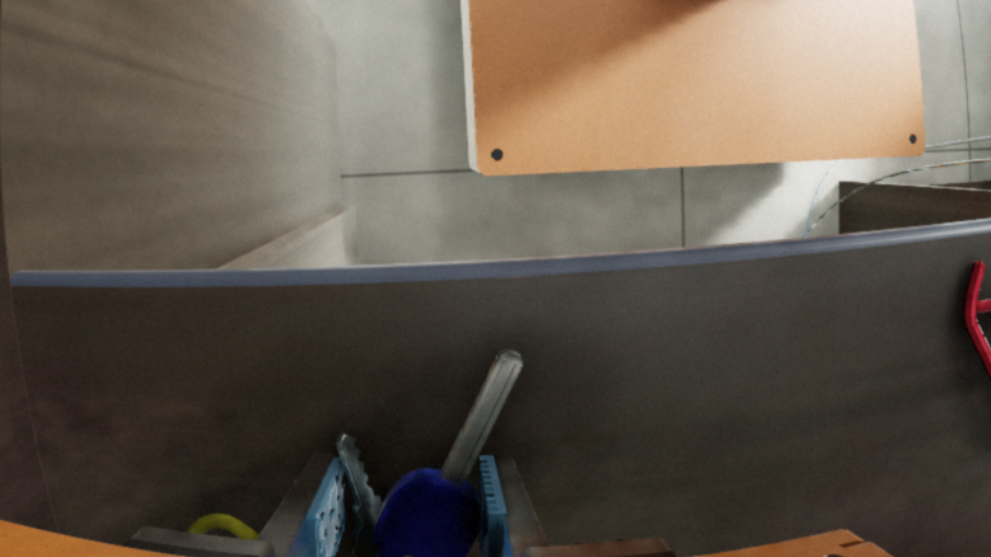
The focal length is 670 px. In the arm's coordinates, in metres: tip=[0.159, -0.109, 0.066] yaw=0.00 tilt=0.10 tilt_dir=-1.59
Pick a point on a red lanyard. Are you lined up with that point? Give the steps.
Red lanyard: pixel (977, 272)
Spot straight below the gripper: (414, 468)
Gap right in the image: about 0.198 m
Gap up in the image: about 0.054 m
Image right, in the arm's axes = (cos(yaw), sin(yaw)) = (cos(0.00), sin(0.00)) = (1.000, 0.000)
Image up, in the arm's axes = (-sin(yaw), cos(yaw)) = (0.000, 1.000)
Move = gap right * image right + gap up * image up = 0.198 * (1.000, 0.000) + 0.054 * (0.000, 1.000) = (0.198, 0.054) m
Goal = tip + move = (0.159, -0.109) + (0.198, 0.054) = (0.357, -0.055) m
Length of the move = sqrt(0.198^2 + 0.054^2) = 0.205 m
Lined up (within 0.02 m)? 0.205 >= 0.02, so no
